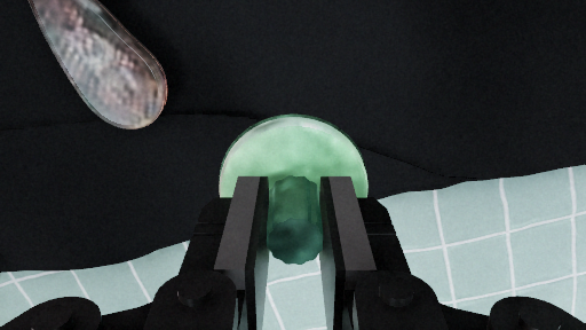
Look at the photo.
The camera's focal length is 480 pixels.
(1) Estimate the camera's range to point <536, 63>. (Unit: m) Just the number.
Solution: 0.238
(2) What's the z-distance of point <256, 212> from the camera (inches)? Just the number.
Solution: 3.7
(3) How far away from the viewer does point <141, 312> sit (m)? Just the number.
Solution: 0.074
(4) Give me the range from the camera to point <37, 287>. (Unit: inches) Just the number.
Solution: 12.1
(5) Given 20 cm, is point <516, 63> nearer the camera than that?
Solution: no
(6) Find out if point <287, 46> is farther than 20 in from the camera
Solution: no
